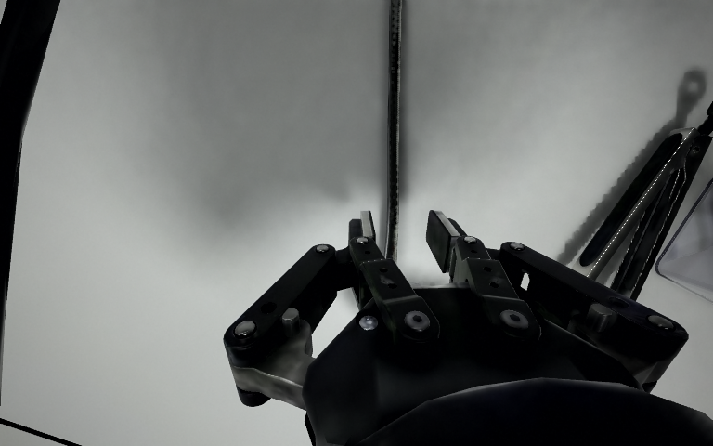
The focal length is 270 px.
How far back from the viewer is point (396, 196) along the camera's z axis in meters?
0.198

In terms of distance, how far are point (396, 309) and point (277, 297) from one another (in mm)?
40

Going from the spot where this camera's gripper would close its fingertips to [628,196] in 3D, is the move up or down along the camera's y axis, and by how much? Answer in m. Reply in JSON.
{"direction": "up", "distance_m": 0.022}

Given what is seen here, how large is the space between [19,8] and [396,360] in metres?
0.097

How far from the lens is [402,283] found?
87 mm

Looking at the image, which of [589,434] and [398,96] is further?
[398,96]

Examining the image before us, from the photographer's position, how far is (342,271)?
11.9cm

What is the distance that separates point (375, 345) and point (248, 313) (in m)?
0.040

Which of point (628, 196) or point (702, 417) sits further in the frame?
point (628, 196)

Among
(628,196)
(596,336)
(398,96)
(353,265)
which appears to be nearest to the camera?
(596,336)

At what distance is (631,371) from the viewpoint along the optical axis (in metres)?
0.073

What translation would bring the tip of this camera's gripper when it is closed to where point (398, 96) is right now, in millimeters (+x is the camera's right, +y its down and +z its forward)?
(3, -91, 19)

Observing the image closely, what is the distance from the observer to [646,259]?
21.0cm

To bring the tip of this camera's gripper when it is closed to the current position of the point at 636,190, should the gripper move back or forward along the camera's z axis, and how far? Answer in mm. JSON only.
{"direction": "forward", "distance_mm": 37}

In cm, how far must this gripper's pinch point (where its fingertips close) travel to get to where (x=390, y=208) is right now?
2.9

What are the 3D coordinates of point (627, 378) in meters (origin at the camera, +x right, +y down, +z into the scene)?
(0.065, 0.037, 0.064)

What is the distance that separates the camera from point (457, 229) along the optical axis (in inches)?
5.80

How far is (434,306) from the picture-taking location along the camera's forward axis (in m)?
0.087

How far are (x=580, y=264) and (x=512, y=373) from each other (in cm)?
20.6

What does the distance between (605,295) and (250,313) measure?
116 millimetres

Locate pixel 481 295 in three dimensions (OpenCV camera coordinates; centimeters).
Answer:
(3.8, 2.2, 8.1)

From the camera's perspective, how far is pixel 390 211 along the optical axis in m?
0.196

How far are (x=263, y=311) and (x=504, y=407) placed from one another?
71mm

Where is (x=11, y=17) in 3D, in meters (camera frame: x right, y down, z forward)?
(-0.055, -0.033, 0.043)

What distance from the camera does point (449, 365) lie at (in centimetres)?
6.8

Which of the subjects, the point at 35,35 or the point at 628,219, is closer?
the point at 35,35

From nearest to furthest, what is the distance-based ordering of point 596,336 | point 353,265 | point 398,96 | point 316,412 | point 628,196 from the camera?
point 316,412, point 596,336, point 353,265, point 398,96, point 628,196
